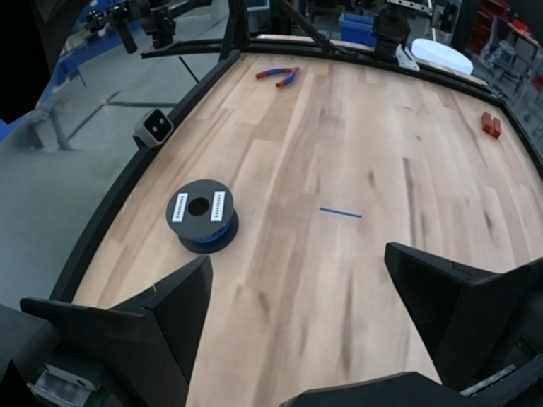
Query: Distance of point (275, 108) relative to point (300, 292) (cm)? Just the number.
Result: 29.8
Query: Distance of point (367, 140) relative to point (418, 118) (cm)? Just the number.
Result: 14.3
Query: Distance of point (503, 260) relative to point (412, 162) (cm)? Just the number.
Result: 18.9
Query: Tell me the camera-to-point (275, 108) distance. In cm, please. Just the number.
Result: 39.9
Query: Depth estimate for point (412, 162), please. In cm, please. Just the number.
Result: 31.9
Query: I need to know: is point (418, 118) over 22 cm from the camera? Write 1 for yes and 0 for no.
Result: 1
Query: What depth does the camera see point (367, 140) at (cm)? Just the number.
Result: 34.7
